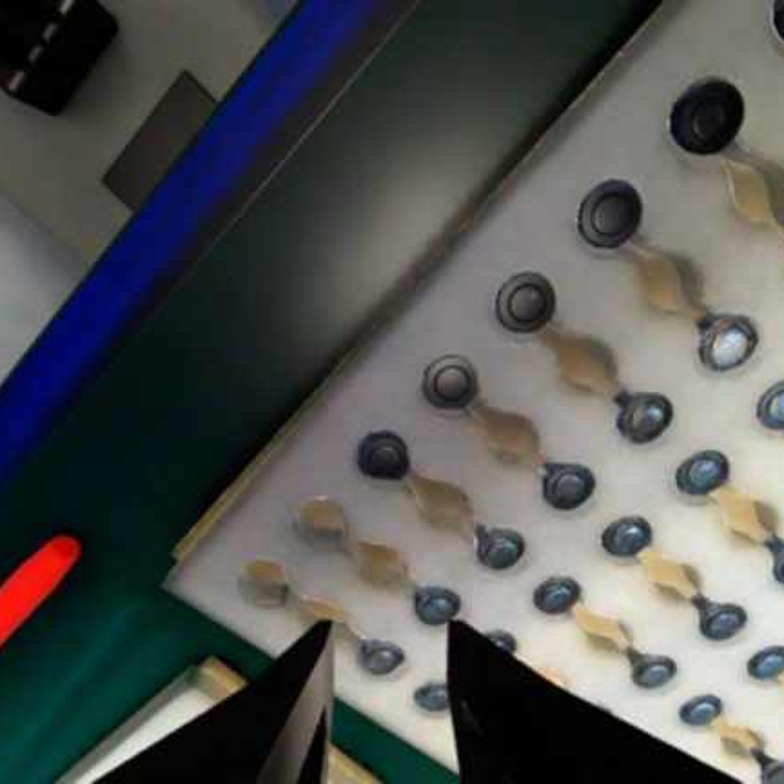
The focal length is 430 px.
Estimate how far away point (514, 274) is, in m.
0.088
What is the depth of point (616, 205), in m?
0.084
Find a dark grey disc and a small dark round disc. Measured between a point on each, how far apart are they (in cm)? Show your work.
Dark grey disc: pixel (460, 389), depth ≈ 9.4 cm
Small dark round disc: pixel (380, 454), depth ≈ 9.8 cm
Offset in the image plane ≈ 2.3 cm
Depth offset = 9.8 − 9.4 = 0.4 cm
Total distance = √(offset in the image plane² + depth offset²) = √(2.3² + 0.4²) = 2.3 cm
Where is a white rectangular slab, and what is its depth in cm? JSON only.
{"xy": [779, 173], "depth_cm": 8.5}
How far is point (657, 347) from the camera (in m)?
0.092
